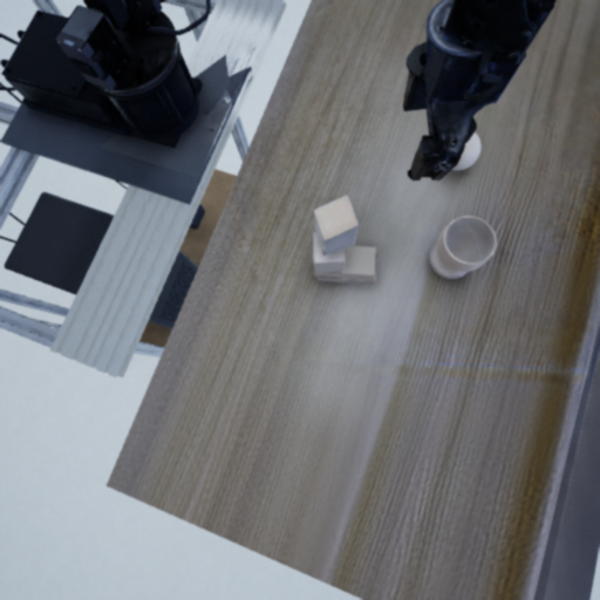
| distance from camera to the cup @ 459,247 | 39cm |
| the flat block @ 362,256 depth value | 39cm |
| the surface at 29,39 vs the surface at 585,532 closest | the surface at 585,532 |
| farther from camera (the surface at 140,141 vs the surface at 490,463) | the surface at 140,141 |
